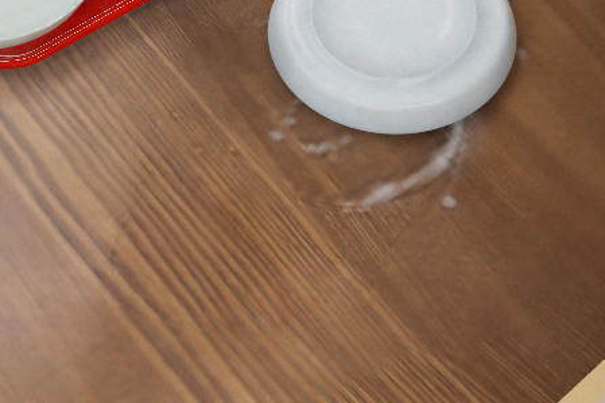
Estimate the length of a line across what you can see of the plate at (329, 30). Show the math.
Actual size ≈ 18.1 cm
Edges: (268, 32), (515, 32)
Size in the image = 515 - 268 = 247 px
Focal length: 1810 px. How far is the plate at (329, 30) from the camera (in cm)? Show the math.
Distance from the camera = focal length × actual size / size in the image = 1810 × 18.1 / 247 = 132.6 cm
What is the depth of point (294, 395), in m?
1.179
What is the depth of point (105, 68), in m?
1.330
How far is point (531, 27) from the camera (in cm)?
134.7
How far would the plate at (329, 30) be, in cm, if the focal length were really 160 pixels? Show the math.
Distance from the camera = focal length × actual size / size in the image = 160 × 18.1 / 247 = 11.7 cm
